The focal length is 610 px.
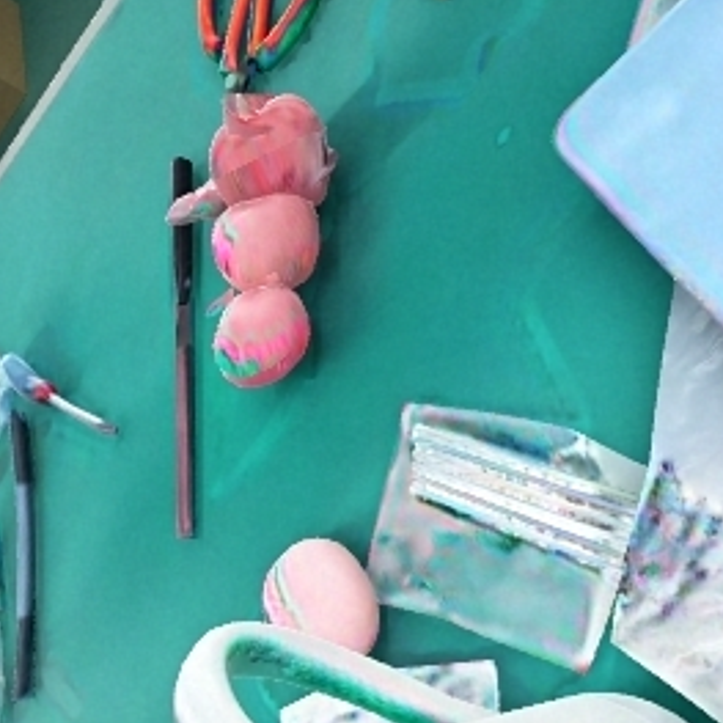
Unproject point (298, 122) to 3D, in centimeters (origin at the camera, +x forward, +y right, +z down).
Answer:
(24.5, -1.9, -7.2)

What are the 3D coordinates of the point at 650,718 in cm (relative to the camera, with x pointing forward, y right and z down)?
(11.9, 6.7, 8.1)

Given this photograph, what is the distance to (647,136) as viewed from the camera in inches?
6.40

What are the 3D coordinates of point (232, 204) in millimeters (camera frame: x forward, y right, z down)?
(258, -45, -50)

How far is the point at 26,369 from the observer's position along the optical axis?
0.404 m

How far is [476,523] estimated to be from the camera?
184 millimetres

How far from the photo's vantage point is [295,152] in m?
0.246

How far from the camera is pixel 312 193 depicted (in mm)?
257

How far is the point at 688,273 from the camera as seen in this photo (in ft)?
0.453

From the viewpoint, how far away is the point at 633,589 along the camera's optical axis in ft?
0.431

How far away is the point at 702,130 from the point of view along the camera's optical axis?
153mm

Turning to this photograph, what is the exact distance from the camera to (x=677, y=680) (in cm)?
10.9
